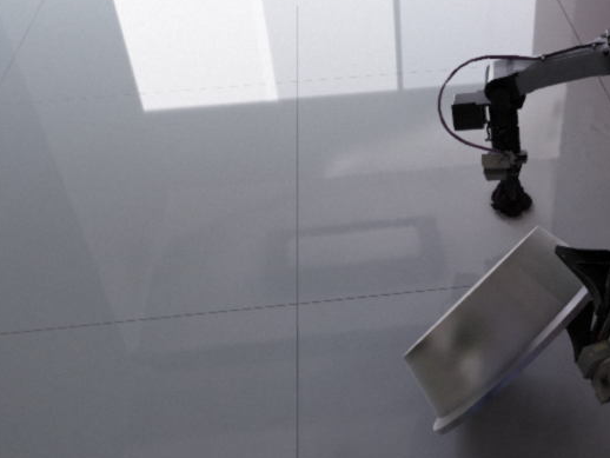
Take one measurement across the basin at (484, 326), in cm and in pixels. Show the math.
Physical span ~ 13.0 cm
Opposite edges: (462, 297), (527, 365)
Span in pixels = sqrt((527 - 462)**2 + (365 - 297)**2) = 94 px
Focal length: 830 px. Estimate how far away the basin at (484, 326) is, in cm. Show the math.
Distance from the camera = focal length * physical span / span in pixels = 830 * 13.0 / 94 = 114.8 cm
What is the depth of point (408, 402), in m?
1.424
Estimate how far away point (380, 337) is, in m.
1.535
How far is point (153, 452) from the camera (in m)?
1.356
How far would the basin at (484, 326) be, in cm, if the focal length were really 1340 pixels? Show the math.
Distance from the camera = focal length * physical span / span in pixels = 1340 * 13.0 / 94 = 185.3 cm
